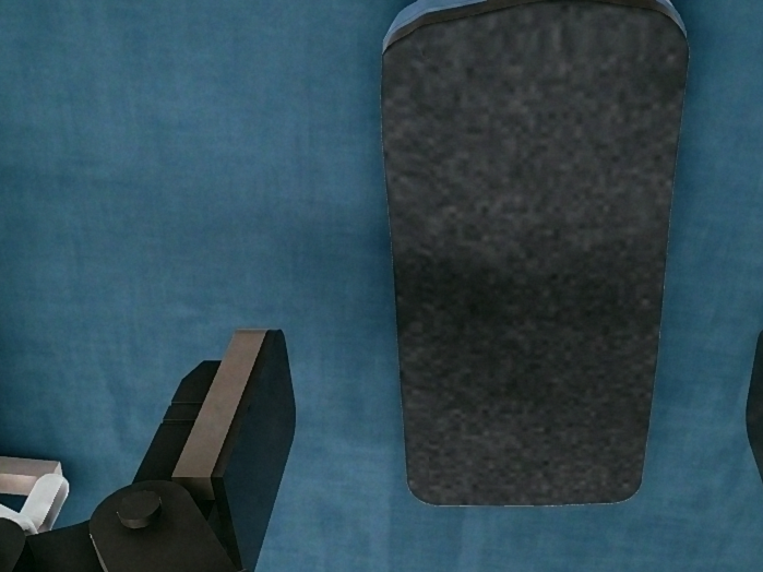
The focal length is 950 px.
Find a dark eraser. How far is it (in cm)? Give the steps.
Location: (548, 215)
Edge pixels: (391, 253), (666, 253)
Apparent size = 666 − 391 = 275 px
Actual size ≈ 5.3 cm
Distance = focal length × actual size / apparent size = 950 × 5.3 / 275 = 18.3 cm
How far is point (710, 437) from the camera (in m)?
0.24
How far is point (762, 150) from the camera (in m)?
0.20
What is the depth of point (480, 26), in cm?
15.9
